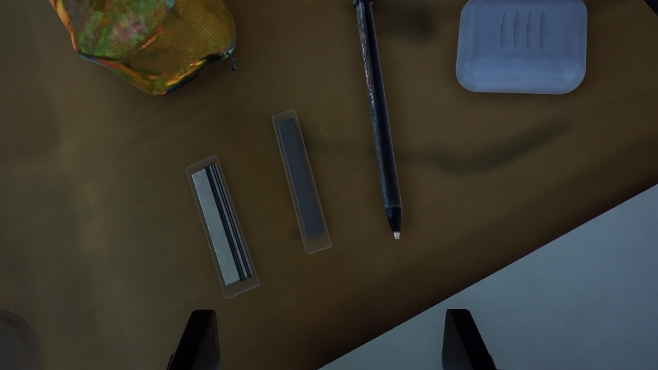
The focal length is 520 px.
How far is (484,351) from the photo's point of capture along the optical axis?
13.7 cm

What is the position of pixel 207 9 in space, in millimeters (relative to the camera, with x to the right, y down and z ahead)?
(-55, -80, 237)

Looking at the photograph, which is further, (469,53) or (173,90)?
(173,90)

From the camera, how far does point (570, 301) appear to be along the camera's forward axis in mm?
188

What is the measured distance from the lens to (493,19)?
217 mm

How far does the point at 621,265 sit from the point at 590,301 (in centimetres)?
1.7

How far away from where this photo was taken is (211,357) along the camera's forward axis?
0.15 m

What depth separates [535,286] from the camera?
0.19 m

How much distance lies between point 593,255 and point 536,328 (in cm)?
3.4

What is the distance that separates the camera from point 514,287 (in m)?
0.19

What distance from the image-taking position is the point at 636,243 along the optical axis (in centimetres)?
18.9

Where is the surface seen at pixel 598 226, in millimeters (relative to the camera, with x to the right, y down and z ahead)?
(100, 15, 194)

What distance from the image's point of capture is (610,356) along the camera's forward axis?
18.0 centimetres

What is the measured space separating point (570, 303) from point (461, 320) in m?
0.06

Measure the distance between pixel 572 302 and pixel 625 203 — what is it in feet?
0.14

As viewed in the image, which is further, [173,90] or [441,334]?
[173,90]

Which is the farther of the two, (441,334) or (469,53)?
(469,53)
